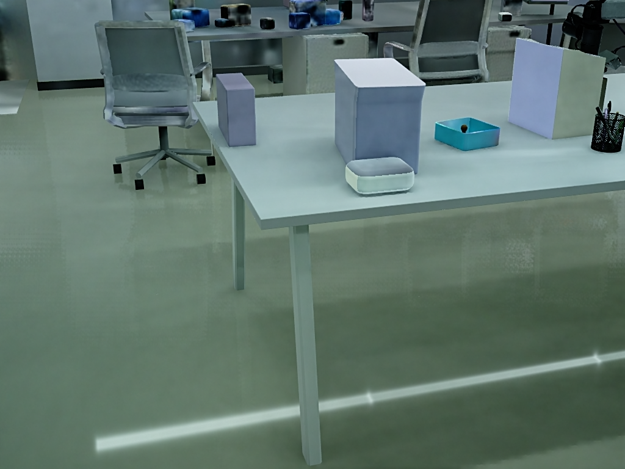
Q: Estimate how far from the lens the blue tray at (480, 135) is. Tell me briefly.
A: Around 2.05m.
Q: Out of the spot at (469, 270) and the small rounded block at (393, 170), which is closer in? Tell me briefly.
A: That's the small rounded block at (393, 170).
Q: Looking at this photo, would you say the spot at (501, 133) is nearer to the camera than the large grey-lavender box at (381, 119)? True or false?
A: false
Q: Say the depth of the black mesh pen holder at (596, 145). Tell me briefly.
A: 2.04m, roughly.
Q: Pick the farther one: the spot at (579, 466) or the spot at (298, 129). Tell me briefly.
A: My answer is the spot at (298, 129).
